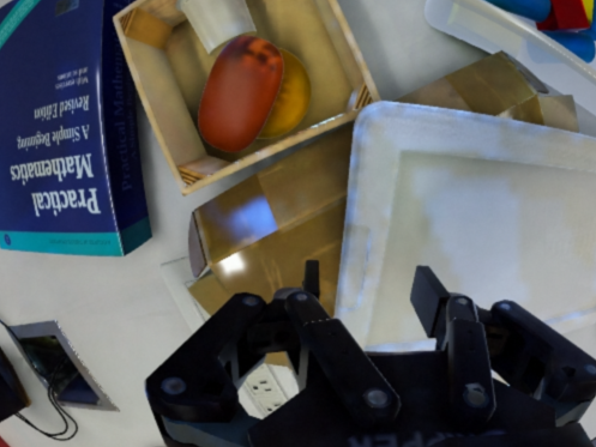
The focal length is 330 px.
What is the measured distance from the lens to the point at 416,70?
0.707 ft

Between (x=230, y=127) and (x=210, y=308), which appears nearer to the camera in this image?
(x=230, y=127)

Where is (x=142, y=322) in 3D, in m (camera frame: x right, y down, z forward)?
(-0.164, 0.106, 0.307)

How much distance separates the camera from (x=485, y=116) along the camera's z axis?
6.21 inches

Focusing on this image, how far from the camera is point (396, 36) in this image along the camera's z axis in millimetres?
208

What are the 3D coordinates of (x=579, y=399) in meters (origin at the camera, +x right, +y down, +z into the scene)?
(0.086, 0.058, 0.064)

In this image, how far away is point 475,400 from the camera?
6.2 centimetres

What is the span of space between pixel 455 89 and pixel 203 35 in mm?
169

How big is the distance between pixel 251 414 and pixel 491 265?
0.305 metres

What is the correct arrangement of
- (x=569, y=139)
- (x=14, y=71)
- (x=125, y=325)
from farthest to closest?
(x=125, y=325), (x=14, y=71), (x=569, y=139)

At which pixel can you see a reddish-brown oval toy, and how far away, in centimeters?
[259,67], 18.3 centimeters

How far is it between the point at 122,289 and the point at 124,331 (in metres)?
0.058

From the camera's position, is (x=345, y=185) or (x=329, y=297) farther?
(x=329, y=297)

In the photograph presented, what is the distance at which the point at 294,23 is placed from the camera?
20.8 cm

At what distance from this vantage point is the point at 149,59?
7.48 inches

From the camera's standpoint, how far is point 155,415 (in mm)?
72

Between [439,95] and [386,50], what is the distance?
63 mm

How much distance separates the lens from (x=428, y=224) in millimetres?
192

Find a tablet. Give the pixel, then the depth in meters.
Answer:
(0, 378), 0.369 meters
